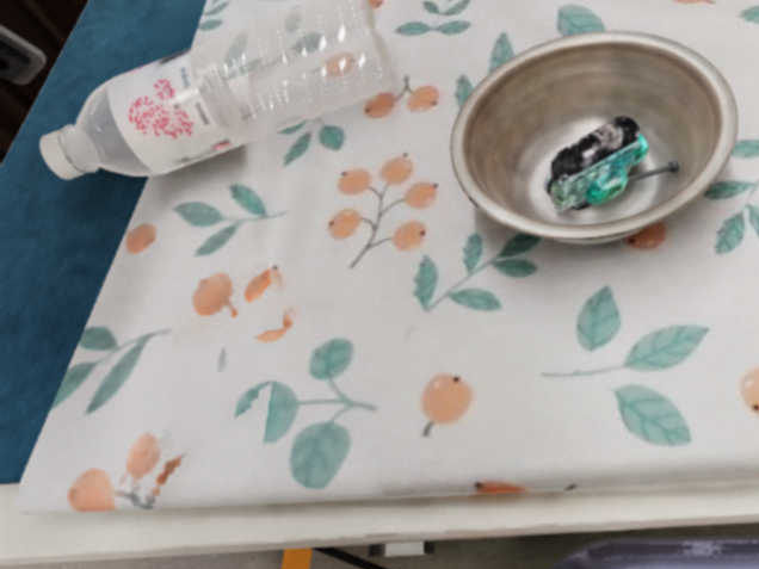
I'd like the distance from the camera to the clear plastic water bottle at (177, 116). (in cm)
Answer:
38.4
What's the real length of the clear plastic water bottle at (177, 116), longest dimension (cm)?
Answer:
21.6
